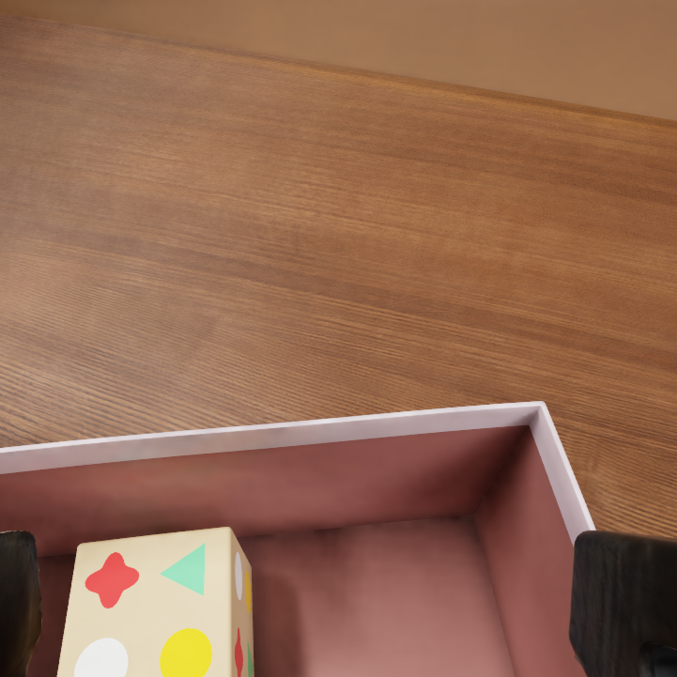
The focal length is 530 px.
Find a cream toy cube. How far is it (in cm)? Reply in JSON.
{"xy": [174, 653], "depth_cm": 15.1}
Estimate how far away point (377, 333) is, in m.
0.283
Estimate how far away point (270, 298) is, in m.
0.300
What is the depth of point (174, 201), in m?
0.352
